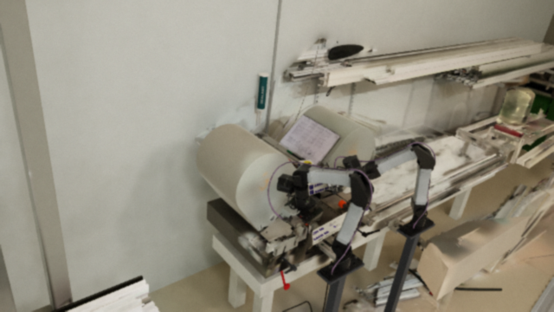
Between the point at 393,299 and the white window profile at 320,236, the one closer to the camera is the white window profile at 320,236.
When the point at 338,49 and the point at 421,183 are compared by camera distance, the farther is the point at 338,49.
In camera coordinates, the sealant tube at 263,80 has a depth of two hundred fifty-seven centimetres.
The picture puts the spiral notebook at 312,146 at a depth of two hundred twenty-nine centimetres.
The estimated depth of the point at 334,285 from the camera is one hundred eighty-six centimetres.
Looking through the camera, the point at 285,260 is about two hundred eight centimetres away.
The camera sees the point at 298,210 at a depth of one hundred seventy-nine centimetres.
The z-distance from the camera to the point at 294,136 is two hundred thirty-eight centimetres.
